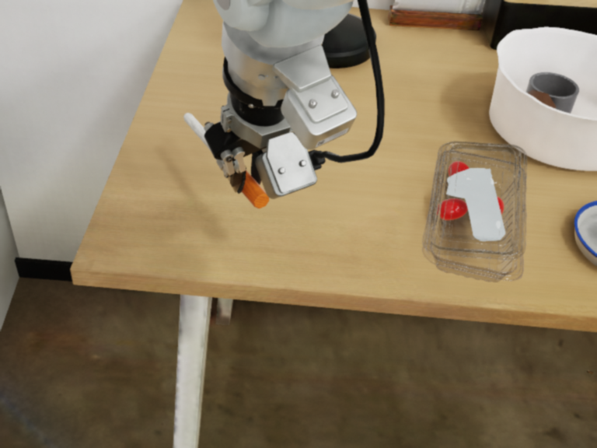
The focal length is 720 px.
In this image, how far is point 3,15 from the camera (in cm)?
126.2

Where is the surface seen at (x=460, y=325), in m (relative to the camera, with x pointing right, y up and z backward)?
(0.379, -0.237, -1.683)

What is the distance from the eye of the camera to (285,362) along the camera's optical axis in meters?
1.567

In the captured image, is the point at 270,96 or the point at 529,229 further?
the point at 529,229

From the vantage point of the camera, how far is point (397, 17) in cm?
117.1

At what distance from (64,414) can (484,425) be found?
0.852 m

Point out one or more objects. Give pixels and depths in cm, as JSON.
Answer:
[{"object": "clear plastic tray", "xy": [481, 179], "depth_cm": 81.8}]

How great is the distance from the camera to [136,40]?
128.4 centimetres

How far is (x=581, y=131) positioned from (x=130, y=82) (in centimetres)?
82.5

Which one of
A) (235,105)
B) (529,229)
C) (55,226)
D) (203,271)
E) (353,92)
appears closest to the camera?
(235,105)

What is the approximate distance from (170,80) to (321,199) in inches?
12.51

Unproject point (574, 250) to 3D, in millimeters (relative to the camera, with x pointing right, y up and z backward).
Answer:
(308, -29, -803)

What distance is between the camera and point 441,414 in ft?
4.914

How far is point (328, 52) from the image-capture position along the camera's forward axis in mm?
1050

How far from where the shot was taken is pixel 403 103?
3.300 feet

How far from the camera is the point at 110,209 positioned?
0.798 meters

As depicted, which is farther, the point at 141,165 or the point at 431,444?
the point at 431,444

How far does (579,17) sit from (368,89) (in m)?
0.363
